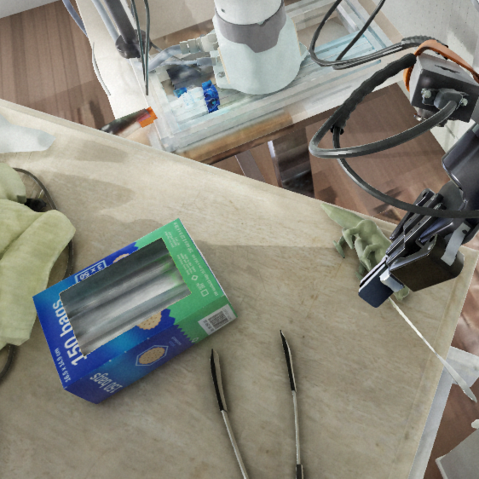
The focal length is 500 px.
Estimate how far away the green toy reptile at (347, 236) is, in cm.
66.3
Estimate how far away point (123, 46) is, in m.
1.010
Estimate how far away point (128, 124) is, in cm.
90.7
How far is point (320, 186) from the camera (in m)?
1.830
